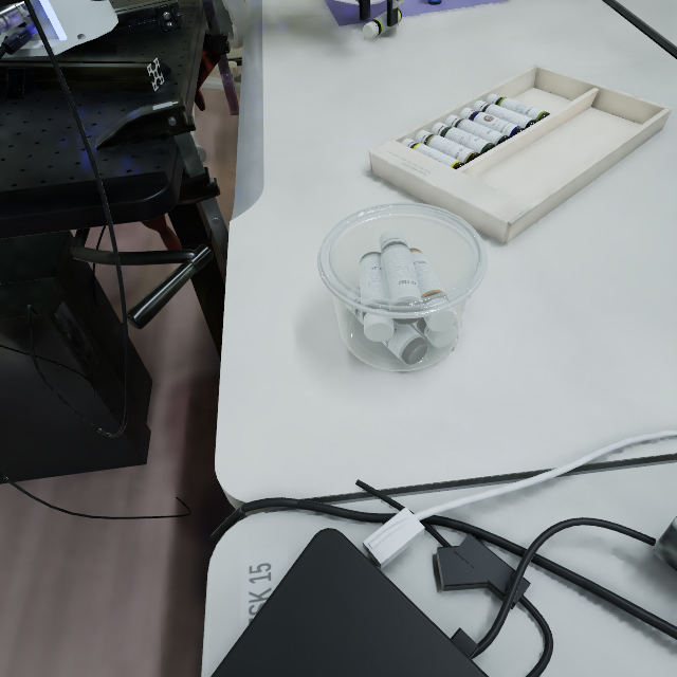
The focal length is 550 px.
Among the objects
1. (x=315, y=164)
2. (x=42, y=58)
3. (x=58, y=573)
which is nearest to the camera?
(x=315, y=164)

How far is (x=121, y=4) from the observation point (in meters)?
0.959

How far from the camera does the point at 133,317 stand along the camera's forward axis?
54.4 cm

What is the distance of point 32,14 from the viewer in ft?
1.202

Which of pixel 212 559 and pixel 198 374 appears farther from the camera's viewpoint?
pixel 198 374

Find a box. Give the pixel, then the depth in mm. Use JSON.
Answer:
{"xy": [602, 131], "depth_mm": 620}

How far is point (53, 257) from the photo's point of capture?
0.955 meters

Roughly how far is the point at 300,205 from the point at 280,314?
158 mm

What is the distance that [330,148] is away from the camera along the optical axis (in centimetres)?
64.2

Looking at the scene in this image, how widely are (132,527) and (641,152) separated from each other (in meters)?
1.080

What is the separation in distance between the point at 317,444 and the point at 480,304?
0.186 meters

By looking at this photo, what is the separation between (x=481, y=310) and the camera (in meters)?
0.453

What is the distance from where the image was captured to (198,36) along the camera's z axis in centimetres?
87.3

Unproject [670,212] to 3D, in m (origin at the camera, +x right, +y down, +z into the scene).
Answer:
(0.316, -0.120, 0.520)

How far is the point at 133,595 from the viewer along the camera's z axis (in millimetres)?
1020

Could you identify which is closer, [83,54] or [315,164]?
[315,164]

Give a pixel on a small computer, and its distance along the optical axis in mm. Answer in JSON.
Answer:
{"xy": [342, 592], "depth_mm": 277}

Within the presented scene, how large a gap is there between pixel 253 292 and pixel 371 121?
0.321m

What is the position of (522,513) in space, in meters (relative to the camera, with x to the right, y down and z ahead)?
(0.114, 0.108, 0.337)

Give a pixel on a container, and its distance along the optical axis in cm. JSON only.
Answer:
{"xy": [369, 341], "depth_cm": 39.3}
